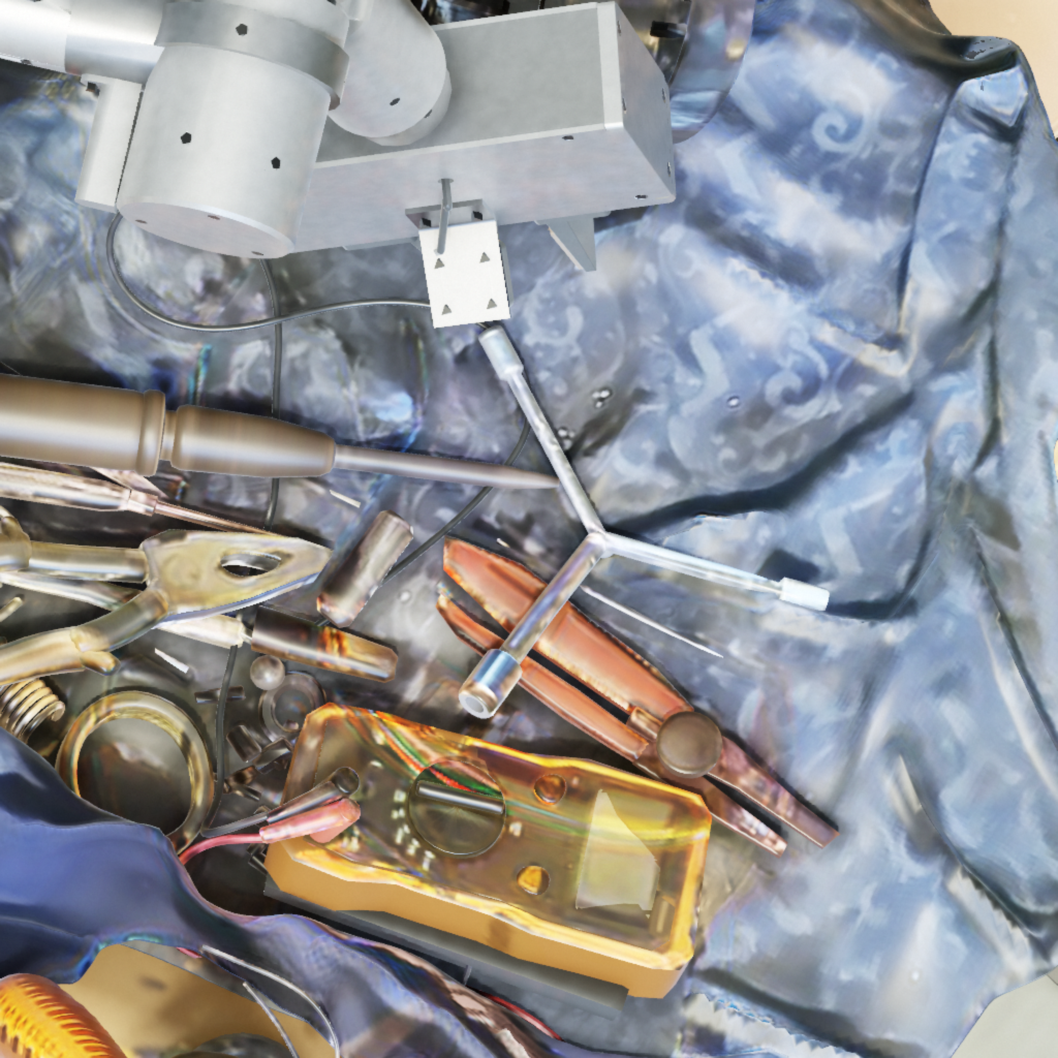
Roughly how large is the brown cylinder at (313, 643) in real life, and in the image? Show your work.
Actual size ≈ 5.5 cm
Opposite edges: (254, 627), (396, 666)
Size in the image = √((396 − 254)² + (666 − 627)²) = 147 px
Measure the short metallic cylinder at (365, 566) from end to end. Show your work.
Actual size ≈ 4.7 cm
Opposite edges: (327, 619), (402, 517)
Size in the image = √((402 − 327)² + (619 − 517)²) = 127 px
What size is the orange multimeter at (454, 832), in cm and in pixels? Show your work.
Actual size ≈ 15.6 cm
Opposite edges: (285, 784), (700, 903)
Size in the image = √((700 − 285)² + (903 − 784)²) = 432 px
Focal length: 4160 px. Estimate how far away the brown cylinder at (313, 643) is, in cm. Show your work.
Depth = focal length × actual size / size in the image = 4160 × 5.5 / 147 = 155.6 cm
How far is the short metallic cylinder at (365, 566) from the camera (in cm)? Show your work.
Depth = focal length × actual size / size in the image = 4160 × 4.7 / 127 = 154.0 cm
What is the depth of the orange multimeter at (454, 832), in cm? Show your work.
Depth = focal length × actual size / size in the image = 4160 × 15.6 / 432 = 150.2 cm
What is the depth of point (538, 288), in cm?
159.6
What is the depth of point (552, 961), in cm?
150.6
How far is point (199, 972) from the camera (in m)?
1.521
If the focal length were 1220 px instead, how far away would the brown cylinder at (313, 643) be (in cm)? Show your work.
Depth = focal length × actual size / size in the image = 1220 × 5.5 / 147 = 45.6 cm
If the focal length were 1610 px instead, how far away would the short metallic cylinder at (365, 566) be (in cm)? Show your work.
Depth = focal length × actual size / size in the image = 1610 × 4.7 / 127 = 59.6 cm
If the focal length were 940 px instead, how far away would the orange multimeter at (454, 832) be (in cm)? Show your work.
Depth = focal length × actual size / size in the image = 940 × 15.6 / 432 = 33.9 cm
